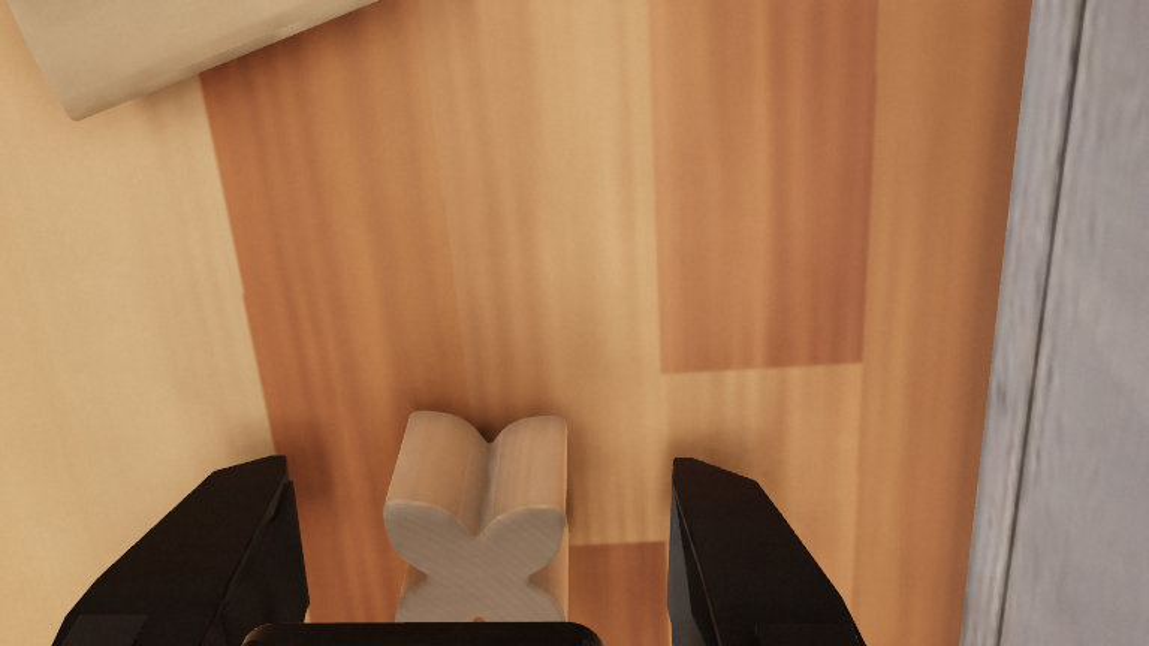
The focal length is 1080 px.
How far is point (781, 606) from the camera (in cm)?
11.9
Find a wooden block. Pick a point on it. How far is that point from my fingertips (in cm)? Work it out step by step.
Where the fingertips would meet: pixel (492, 527), depth ≈ 15.4 cm
Wooden block: pixel (478, 557), depth ≈ 14.4 cm
Ahead = object depth - fingertip depth = 14.4 - 15.4 = -1.0 cm
Right of the fingertips ≈ -0.1 cm
Down from the fingertips ≈ 0.2 cm
Straight-line distance = √(ahead² + right² + down²) = √((-1.0)² + (-0.1)² + 0.2²) = 1.0 cm
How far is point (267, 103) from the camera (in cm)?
14.4
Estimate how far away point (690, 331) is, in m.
0.158
